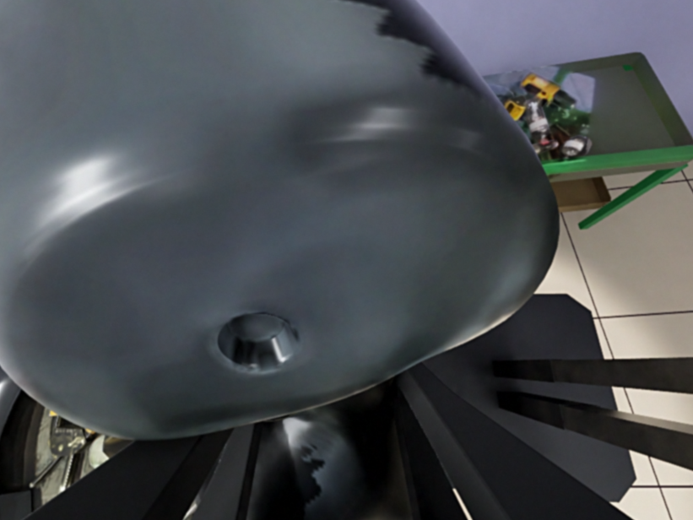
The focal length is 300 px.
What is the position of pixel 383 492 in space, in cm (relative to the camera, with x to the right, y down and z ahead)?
(1.1, 7.1, 9.3)

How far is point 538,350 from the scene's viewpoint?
1064 millimetres

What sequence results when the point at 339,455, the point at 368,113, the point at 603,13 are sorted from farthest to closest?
1. the point at 603,13
2. the point at 339,455
3. the point at 368,113

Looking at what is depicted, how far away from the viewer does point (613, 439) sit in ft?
1.829

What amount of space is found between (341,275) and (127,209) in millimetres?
23

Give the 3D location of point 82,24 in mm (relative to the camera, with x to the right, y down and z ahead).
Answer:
(-28, -24, 29)

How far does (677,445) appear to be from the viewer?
1.469 feet

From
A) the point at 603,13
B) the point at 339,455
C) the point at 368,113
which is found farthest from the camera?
the point at 603,13

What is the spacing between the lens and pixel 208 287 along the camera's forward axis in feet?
0.108

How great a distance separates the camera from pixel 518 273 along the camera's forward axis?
0.140 feet

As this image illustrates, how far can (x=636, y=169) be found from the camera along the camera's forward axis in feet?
3.280

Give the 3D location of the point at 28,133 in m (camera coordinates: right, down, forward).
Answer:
(-0.031, -0.012, 0.027)

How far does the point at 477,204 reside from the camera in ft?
0.114

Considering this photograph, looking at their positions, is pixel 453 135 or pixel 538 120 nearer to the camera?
pixel 453 135

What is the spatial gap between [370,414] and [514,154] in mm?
85

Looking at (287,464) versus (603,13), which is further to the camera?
(603,13)

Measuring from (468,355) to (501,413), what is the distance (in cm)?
19.1

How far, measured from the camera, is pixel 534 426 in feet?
3.259

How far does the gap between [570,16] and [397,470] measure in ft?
4.618

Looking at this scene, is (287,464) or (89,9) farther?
(287,464)

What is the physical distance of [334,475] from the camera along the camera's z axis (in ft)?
0.295

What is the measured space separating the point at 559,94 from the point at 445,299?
1307mm

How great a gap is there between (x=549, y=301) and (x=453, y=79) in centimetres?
129.5
